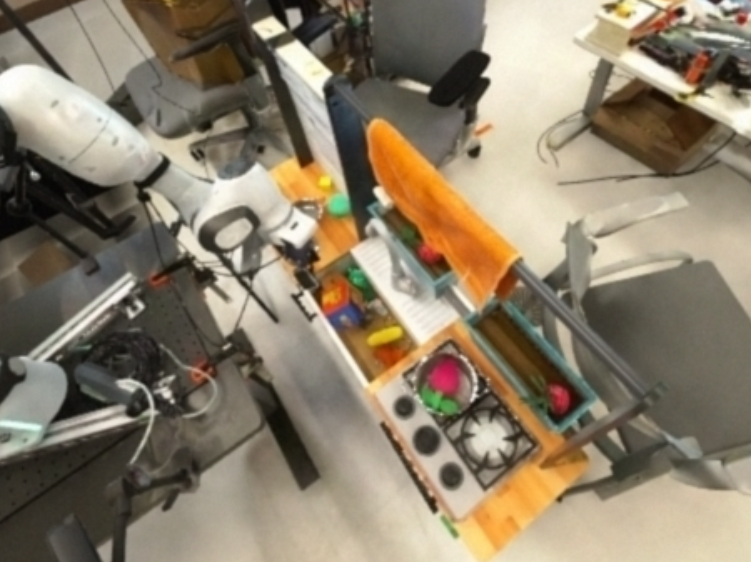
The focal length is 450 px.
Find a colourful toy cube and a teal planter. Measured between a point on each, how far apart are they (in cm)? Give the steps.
Colourful toy cube: at (347, 299), depth ≈ 109.0 cm
Teal planter: at (531, 354), depth ≈ 87.9 cm
Gap across the image ≈ 39.6 cm
Depth gap = 109.0 - 87.9 = 21.1 cm
Total distance = √(gap across the image² + depth gap²) = √(39.6² + 21.1²) = 44.9 cm
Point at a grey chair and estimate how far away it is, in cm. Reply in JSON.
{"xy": [660, 311], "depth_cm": 116.3}
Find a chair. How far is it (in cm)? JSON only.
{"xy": [164, 120], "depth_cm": 162.6}
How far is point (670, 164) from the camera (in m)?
1.88
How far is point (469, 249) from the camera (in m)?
0.66
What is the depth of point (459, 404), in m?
0.93
